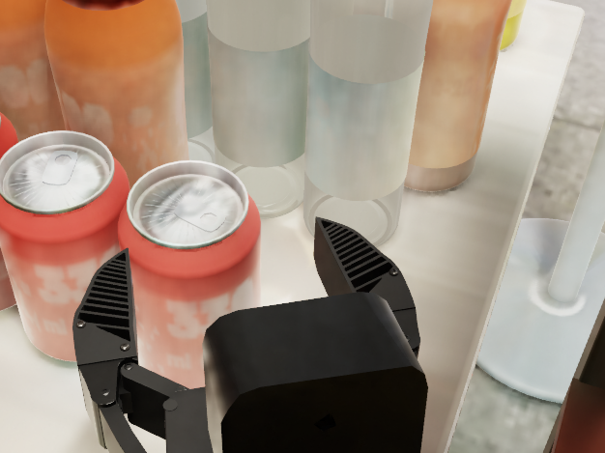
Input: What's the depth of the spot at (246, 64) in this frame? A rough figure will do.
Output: 20 inches
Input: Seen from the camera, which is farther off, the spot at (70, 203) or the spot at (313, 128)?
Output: the spot at (313, 128)
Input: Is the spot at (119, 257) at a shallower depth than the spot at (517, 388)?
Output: yes
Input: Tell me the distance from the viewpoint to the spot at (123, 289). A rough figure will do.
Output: 15 inches
